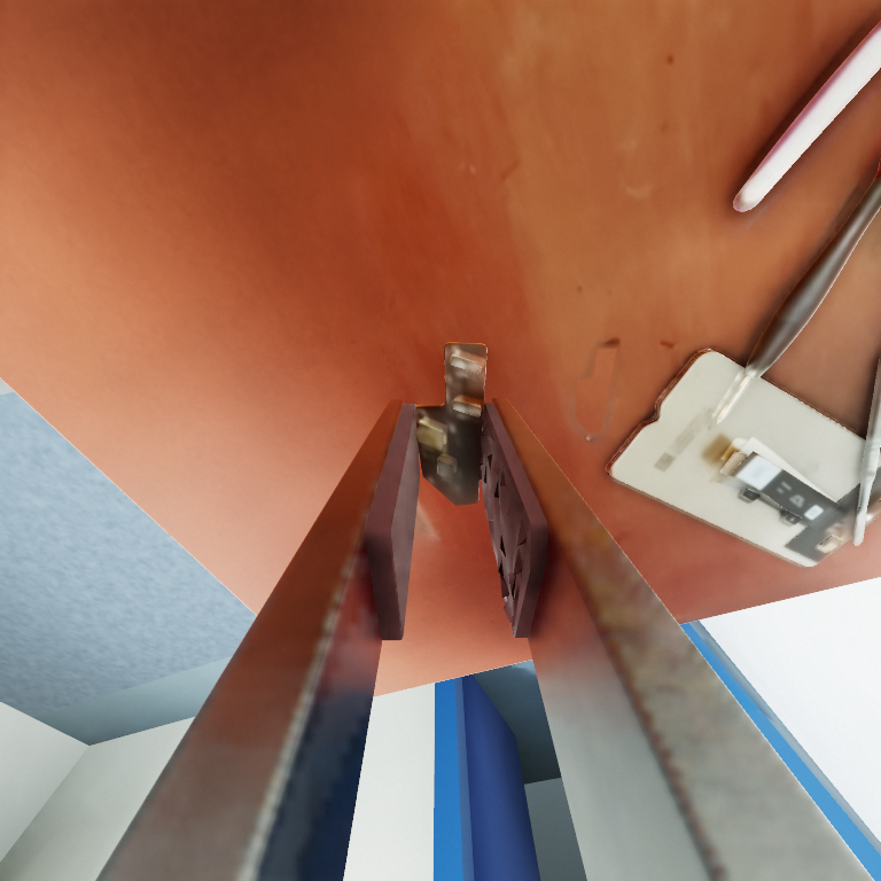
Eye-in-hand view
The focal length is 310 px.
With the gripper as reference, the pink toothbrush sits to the right.
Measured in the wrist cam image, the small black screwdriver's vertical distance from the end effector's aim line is 4 cm up.
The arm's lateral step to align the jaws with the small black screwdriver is 15 cm right.
